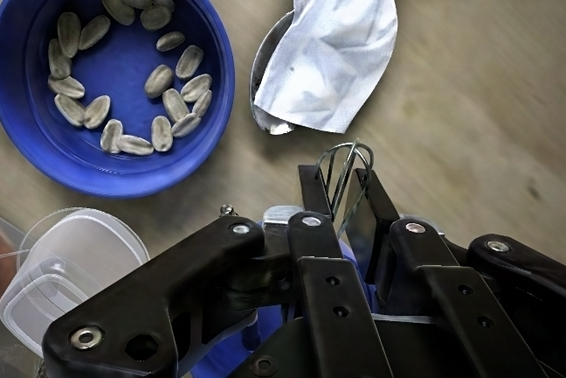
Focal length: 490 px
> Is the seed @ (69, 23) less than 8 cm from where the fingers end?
nope
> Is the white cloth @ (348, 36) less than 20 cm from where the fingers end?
yep
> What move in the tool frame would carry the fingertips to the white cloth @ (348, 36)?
right 1.7 cm, up 4.0 cm and forward 8.2 cm
